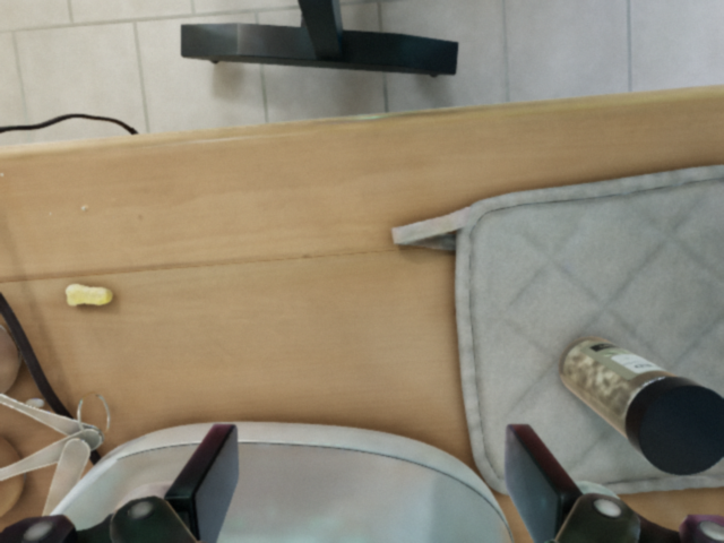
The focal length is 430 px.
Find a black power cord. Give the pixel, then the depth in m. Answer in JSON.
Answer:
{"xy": [40, 375], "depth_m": 0.277}

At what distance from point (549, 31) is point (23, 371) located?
1259mm

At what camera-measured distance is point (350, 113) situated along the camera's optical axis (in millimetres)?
1114

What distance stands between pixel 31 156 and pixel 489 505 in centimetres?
35.6

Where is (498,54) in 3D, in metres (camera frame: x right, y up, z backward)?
(0.346, 0.550, -1.097)

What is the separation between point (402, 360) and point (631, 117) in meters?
0.213

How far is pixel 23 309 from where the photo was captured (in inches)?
11.34

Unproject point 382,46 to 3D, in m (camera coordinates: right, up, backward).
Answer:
(0.046, 0.496, -0.953)

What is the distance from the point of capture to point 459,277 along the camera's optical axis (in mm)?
275

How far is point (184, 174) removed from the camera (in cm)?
27.7

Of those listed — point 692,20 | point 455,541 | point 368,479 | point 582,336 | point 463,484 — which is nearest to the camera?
point 455,541

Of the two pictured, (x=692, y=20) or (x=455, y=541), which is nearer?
(x=455, y=541)

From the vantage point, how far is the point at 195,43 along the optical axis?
0.970 meters

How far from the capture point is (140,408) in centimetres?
29.6

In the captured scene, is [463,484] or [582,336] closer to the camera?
[463,484]

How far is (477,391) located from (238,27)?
967 millimetres

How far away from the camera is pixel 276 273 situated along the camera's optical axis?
0.933 feet

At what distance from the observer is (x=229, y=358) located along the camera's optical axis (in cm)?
29.2
